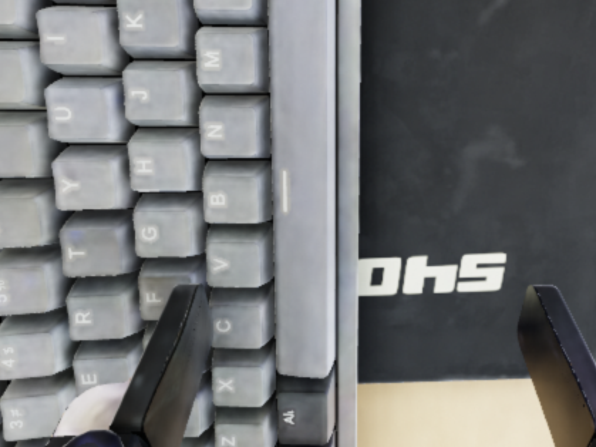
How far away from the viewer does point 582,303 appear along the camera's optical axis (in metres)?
0.157

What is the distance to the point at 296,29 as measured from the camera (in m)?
0.111

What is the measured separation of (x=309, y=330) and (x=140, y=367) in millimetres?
48

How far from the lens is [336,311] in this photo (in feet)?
0.513

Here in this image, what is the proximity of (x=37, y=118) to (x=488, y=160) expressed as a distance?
0.134 metres

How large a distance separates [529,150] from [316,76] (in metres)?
0.080

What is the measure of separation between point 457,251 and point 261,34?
0.098 metres

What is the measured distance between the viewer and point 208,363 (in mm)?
152

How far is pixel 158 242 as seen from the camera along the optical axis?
0.440 feet

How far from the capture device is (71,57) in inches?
4.62

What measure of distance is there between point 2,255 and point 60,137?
0.130ft

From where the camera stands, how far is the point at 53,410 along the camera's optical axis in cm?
15.0

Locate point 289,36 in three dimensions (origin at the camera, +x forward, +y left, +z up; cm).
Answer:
(11.2, 0.2, 4.9)

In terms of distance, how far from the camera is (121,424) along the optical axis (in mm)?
99

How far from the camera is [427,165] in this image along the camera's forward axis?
0.147 metres

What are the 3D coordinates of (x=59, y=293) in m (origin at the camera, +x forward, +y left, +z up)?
(0.142, 0.065, -0.018)

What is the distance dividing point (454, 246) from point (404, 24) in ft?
0.256

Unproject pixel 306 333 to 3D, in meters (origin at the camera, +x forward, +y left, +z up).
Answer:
(0.138, -0.004, -0.031)
